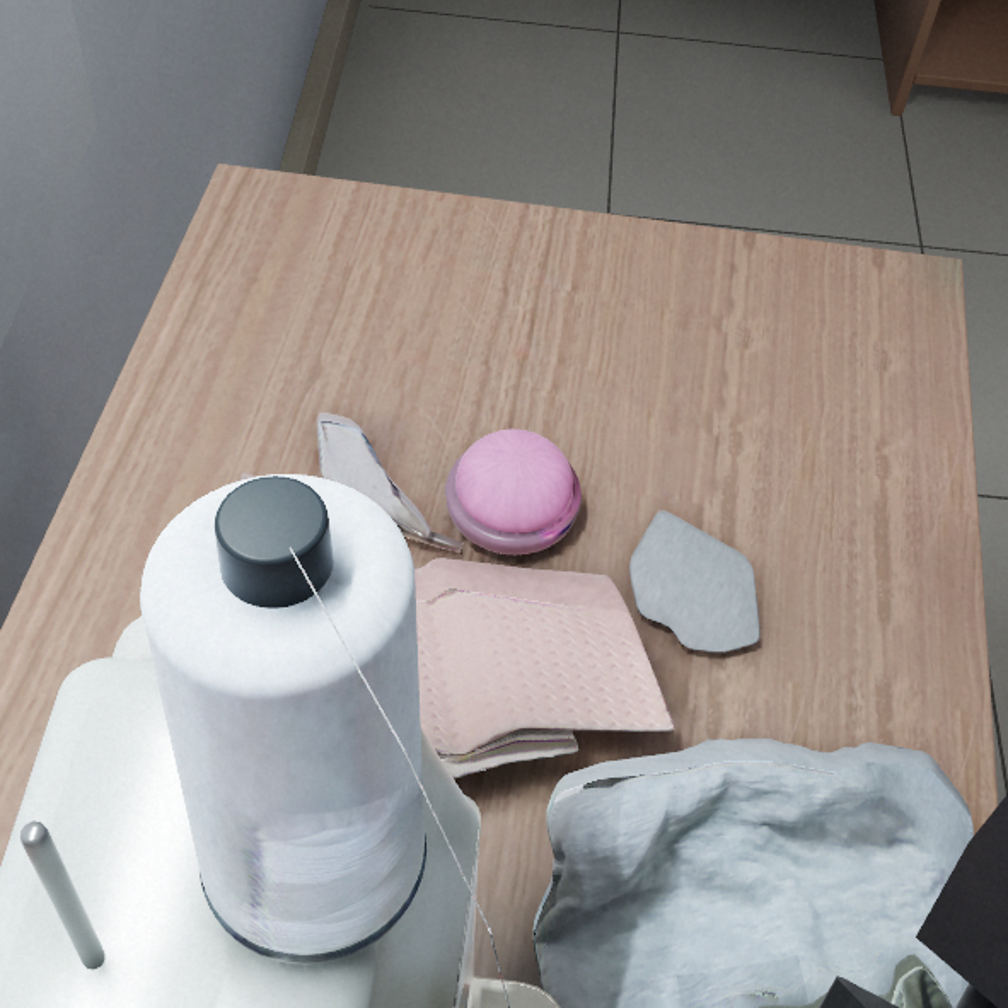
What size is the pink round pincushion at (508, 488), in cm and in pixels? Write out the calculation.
Real span ≈ 6.4 cm
Edge pixels: (468, 448), (559, 539)
Span in the image = √((559 - 468)² + (539 - 448)²) = 129 px
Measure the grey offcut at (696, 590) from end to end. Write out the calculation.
Real span ≈ 7.1 cm
Edge pixels: (633, 554), (758, 626)
Span in the image = √((758 - 633)² + (626 - 554)²) = 144 px
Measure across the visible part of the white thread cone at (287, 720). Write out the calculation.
Real span ≈ 4.4 cm
Edge pixels: (172, 746), (419, 691)
Span in the image = √((419 - 172)² + (746 - 691)²) = 253 px
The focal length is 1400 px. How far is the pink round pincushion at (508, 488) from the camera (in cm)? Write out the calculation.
Depth = focal length × real span / span in the image = 1400 × 6.4 / 129 = 69.5 cm
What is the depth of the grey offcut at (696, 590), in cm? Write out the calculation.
Depth = focal length × real span / span in the image = 1400 × 7.1 / 144 = 69.0 cm
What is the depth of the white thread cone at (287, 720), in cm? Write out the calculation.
Depth = focal length × real span / span in the image = 1400 × 4.4 / 253 = 24.3 cm
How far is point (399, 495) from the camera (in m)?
0.697
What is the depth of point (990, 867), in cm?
36.7
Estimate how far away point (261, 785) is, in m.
0.242
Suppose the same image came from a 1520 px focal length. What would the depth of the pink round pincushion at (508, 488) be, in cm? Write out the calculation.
Depth = focal length × real span / span in the image = 1520 × 6.4 / 129 = 75.4 cm
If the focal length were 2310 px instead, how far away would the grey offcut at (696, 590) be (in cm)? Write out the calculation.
Depth = focal length × real span / span in the image = 2310 × 7.1 / 144 = 113.9 cm
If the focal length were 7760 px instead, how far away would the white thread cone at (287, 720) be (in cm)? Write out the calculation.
Depth = focal length × real span / span in the image = 7760 × 4.4 / 253 = 135.0 cm
